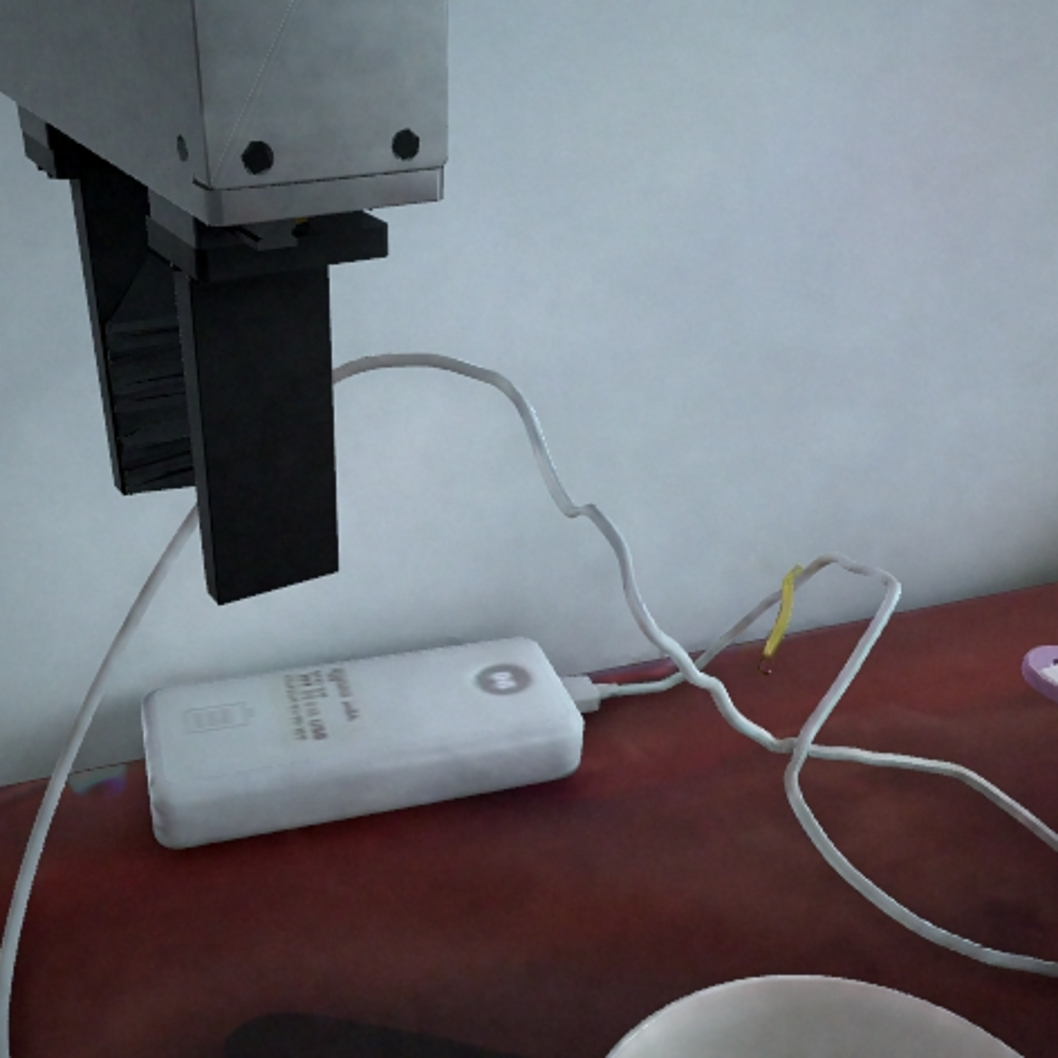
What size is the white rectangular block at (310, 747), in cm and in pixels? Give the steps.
Real span ≈ 14.8 cm
Edges: (148, 771), (578, 709)
Span in the image = √((578 − 148)² + (771 − 709)²) = 434 px
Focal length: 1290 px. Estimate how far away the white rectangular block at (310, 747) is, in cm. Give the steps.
Depth = focal length × real span / span in the image = 1290 × 14.8 / 434 = 44.0 cm
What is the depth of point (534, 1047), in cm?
36.7
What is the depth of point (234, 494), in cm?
27.0
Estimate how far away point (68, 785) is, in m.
0.454
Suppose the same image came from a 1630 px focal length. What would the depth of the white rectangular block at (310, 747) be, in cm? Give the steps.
Depth = focal length × real span / span in the image = 1630 × 14.8 / 434 = 55.6 cm
